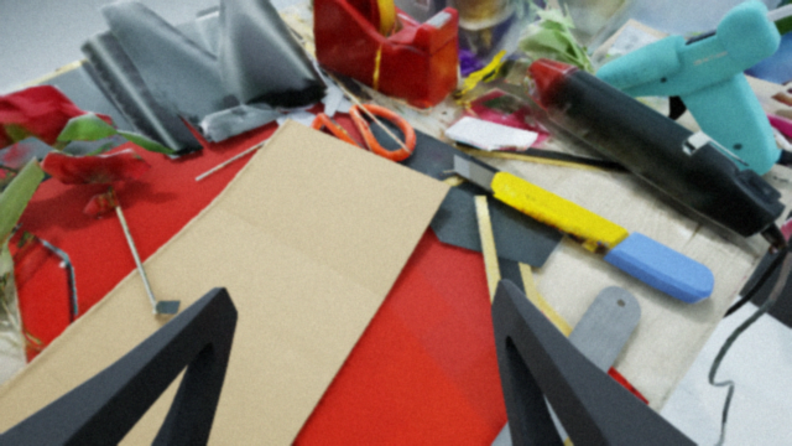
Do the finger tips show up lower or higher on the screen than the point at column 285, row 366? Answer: In the image, the finger tips appear higher than the point at column 285, row 366.
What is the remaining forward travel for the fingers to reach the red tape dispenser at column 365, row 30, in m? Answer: Close to 0.319 m.
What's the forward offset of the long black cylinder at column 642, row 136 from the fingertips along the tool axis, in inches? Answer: The long black cylinder at column 642, row 136 is 7.8 in ahead.
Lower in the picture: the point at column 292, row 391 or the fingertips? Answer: The point at column 292, row 391 is lower in the picture.
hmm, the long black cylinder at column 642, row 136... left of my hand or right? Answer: Pretty sure it's right.
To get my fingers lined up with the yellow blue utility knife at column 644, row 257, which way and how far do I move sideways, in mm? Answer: I'd say 182 mm right.
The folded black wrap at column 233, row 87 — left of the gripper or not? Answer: yes
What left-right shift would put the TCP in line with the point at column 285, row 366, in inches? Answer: 2.3 in left, more or less.
